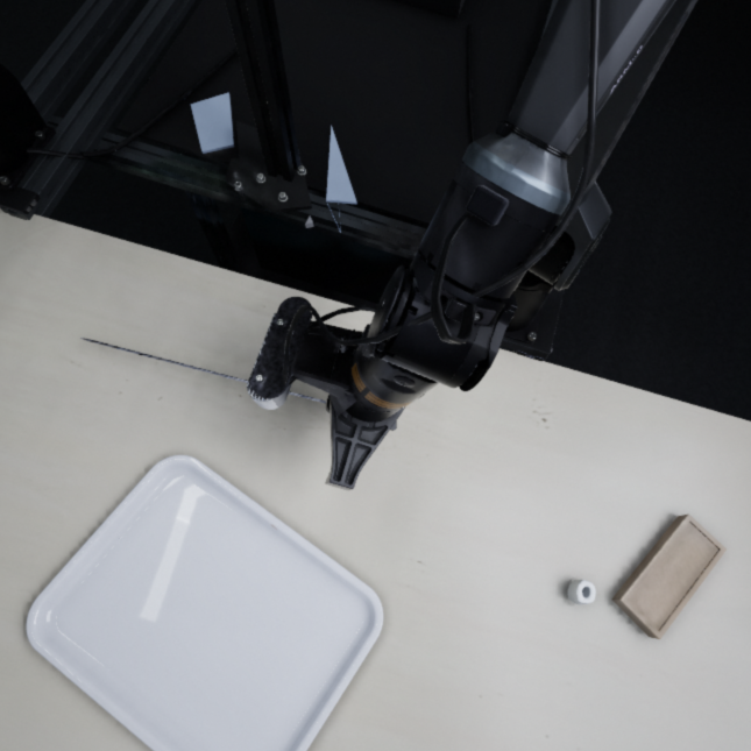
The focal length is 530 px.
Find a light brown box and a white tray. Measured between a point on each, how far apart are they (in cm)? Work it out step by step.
Light brown box: at (666, 592), depth ~ 49.3 cm
White tray: at (214, 687), depth ~ 44.8 cm
Offset across the image ~ 40.6 cm
Depth offset = 49.3 - 44.8 = 4.5 cm
Distance = sqrt(offset across the image**2 + depth offset**2) = sqrt(40.6**2 + 4.5**2) = 40.8 cm
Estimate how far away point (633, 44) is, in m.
0.22
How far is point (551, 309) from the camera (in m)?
0.59
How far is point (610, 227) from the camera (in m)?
1.59
